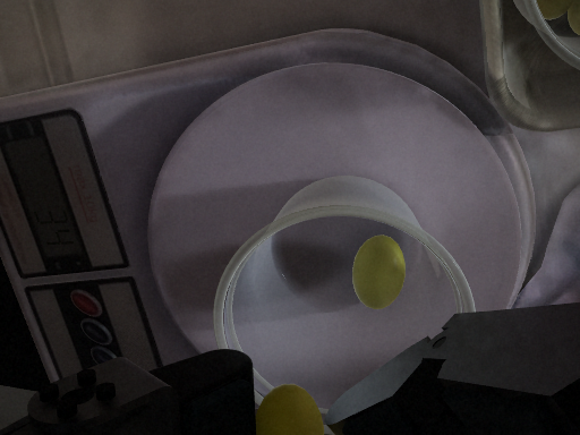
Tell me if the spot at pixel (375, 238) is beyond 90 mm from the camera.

yes

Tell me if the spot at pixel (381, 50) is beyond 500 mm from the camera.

no

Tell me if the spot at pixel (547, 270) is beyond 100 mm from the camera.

yes

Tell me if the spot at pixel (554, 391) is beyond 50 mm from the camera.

yes

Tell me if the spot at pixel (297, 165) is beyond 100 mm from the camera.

yes

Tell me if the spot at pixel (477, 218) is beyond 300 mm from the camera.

no

